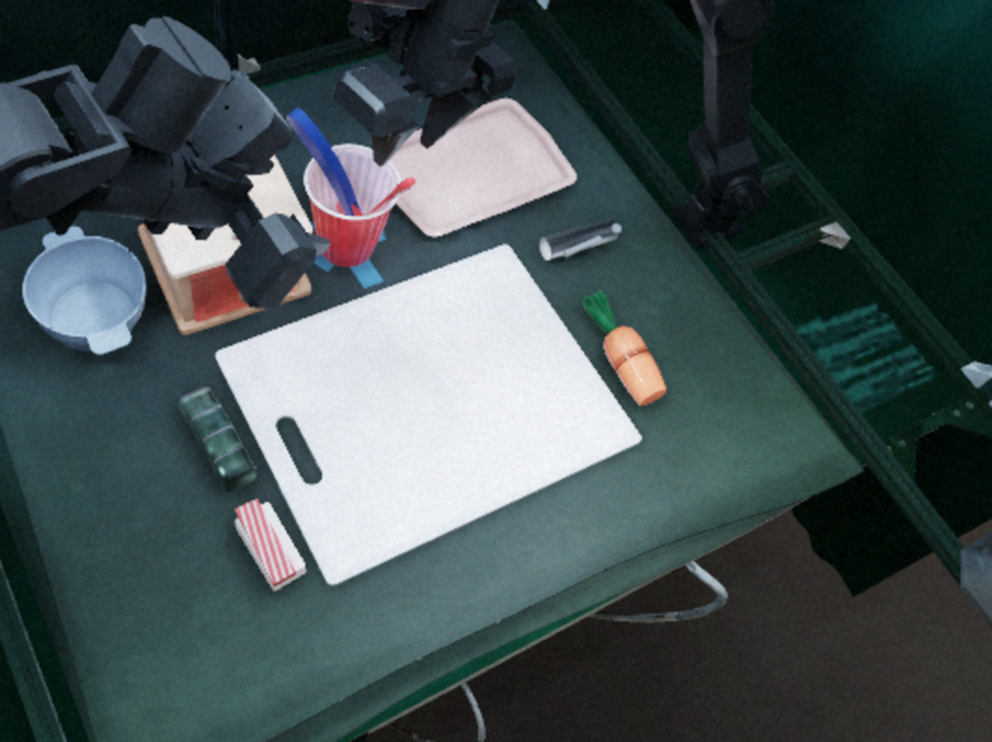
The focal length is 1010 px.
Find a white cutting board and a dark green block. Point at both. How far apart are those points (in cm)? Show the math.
White cutting board: at (388, 391), depth: about 105.6 cm
Dark green block: at (222, 441), depth: about 97.3 cm
Gap across the image: about 16.3 cm
Depth gap = 105.6 - 97.3 = 8.3 cm
Total distance = sqrt(gap across the image^2 + depth gap^2) = sqrt(16.3^2 + 8.3^2) = 18.3 cm
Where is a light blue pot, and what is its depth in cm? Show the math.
Location: (79, 281)
Edge pixels: (29, 267), (141, 314)
Size in pixels = sqrt((141 - 29)^2 + (314 - 267)^2) = 121 px
Physical size: about 12.1 cm
Distance = focal length * physical size / size in pixels = 1010 * 12.1 / 121 = 101.0 cm
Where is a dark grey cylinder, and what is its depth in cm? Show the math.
Location: (609, 231)
Edge pixels: (539, 251), (621, 227)
Size in pixels = sqrt((621 - 539)^2 + (251 - 227)^2) = 85 px
Physical size: about 10.0 cm
Distance = focal length * physical size / size in pixels = 1010 * 10.0 / 85 = 118.8 cm
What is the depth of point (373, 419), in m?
1.037
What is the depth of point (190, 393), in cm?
99.5
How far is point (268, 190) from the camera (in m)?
1.033
